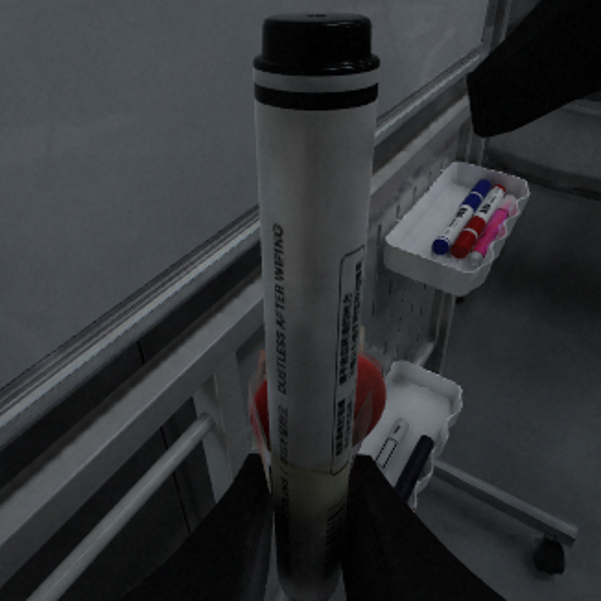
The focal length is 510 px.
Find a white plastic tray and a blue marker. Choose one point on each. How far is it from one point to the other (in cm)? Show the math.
White plastic tray: pixel (428, 218), depth ≈ 53.6 cm
Blue marker: pixel (469, 201), depth ≈ 53.2 cm
Offset across the image ≈ 4.4 cm
Depth offset = 53.6 − 53.2 = 0.4 cm
Distance = √(offset across the image² + depth offset²) = √(4.4² + 0.4²) = 4.4 cm
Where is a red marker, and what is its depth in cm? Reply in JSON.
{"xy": [489, 207], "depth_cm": 52.7}
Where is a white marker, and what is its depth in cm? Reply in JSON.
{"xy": [288, 402], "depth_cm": 8.1}
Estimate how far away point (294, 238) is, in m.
0.066
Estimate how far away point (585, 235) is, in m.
1.679
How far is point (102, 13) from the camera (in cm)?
15.8
